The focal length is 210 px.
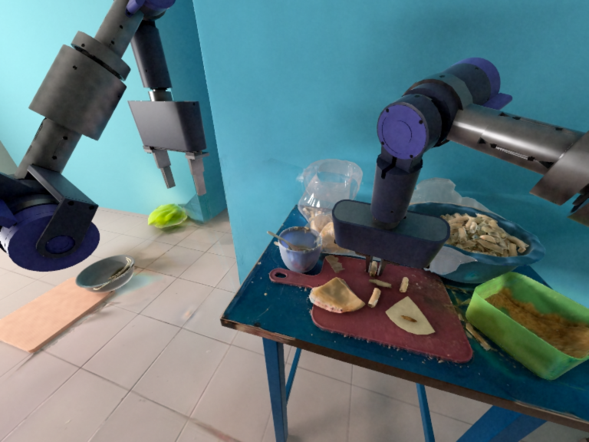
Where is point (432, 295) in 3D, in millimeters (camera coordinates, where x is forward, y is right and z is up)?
(408, 264, -141)

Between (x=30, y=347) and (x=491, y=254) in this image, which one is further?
(x=30, y=347)

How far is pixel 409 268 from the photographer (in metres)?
0.471

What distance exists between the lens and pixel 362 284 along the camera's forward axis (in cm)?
43.3

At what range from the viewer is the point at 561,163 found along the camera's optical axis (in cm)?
13.8

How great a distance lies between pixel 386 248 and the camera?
1.094ft

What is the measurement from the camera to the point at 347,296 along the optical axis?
388 millimetres

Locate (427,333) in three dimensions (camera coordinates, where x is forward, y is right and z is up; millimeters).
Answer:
(340, 211, -178)

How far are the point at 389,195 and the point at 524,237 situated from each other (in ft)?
1.285

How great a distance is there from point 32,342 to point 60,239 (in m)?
1.462

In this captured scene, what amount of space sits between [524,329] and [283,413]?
2.148 feet

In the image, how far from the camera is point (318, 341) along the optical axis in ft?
1.105

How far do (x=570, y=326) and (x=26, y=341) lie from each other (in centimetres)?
198.3

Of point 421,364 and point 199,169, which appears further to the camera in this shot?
point 199,169

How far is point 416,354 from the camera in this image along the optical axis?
0.320 metres

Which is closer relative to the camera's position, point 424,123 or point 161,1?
point 424,123

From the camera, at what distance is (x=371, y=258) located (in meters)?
0.421
